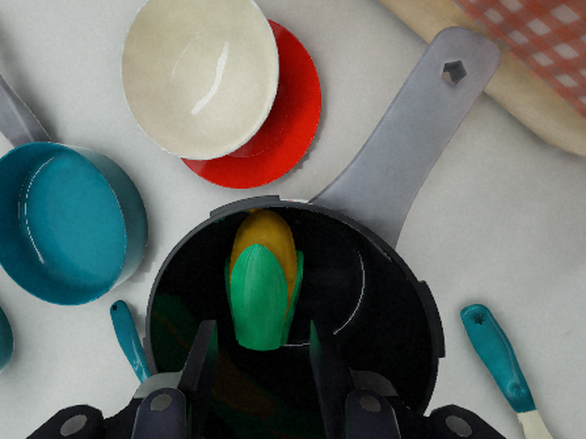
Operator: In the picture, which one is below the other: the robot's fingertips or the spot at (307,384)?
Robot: The spot at (307,384)
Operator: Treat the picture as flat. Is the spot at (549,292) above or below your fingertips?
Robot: Above
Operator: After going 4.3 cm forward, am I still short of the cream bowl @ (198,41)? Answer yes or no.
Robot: Yes
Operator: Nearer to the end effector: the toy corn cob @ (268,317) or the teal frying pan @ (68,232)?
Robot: The toy corn cob
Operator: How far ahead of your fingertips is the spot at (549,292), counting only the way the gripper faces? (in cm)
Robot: About 4.5 cm
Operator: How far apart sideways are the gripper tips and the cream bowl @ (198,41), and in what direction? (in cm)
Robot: Left by 3.7 cm
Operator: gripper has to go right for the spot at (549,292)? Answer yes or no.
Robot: Yes
